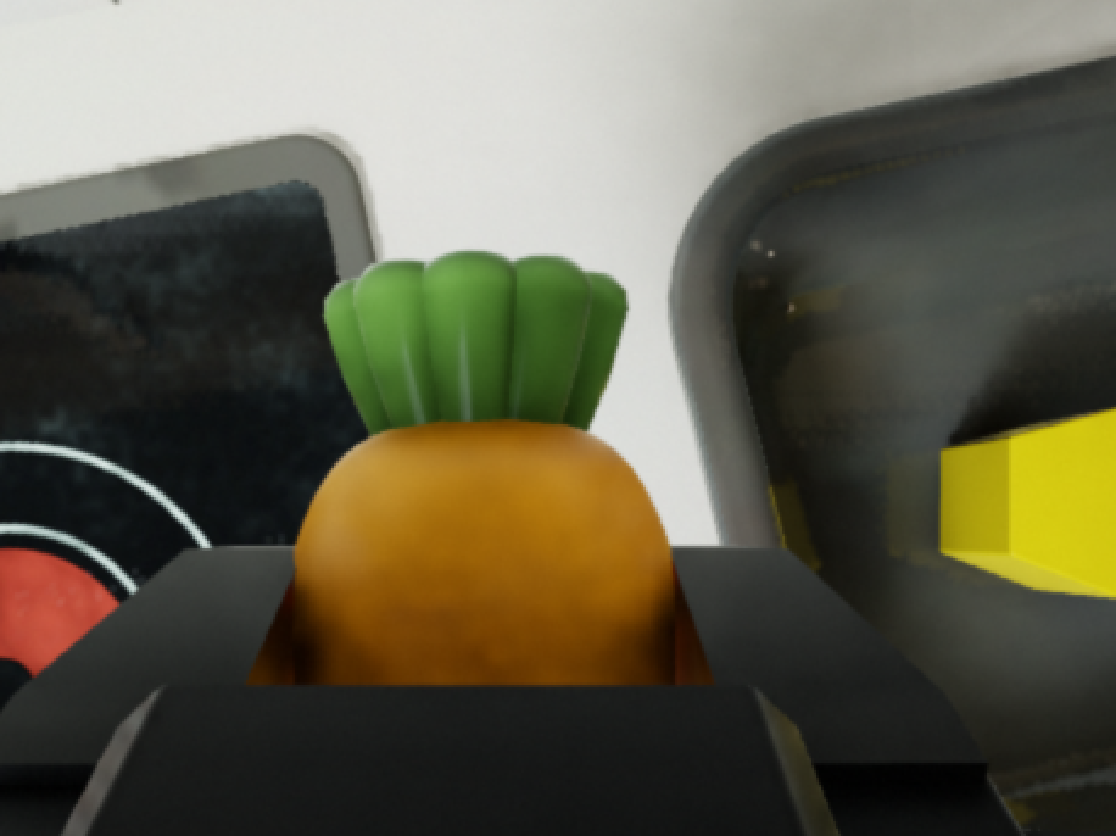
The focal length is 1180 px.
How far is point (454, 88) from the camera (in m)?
0.236
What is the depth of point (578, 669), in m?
0.098
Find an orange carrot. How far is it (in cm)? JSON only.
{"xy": [488, 427], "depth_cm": 10.7}
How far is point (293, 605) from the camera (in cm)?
10.7
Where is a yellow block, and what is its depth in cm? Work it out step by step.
Position in the image: (1080, 513)
Endpoints: (1064, 417), (1064, 592)
Size in the image = 592 − 417 = 175 px
True size ≈ 4.0 cm
Depth = focal length × true size / size in the image = 1180 × 4.0 / 175 = 27.0 cm
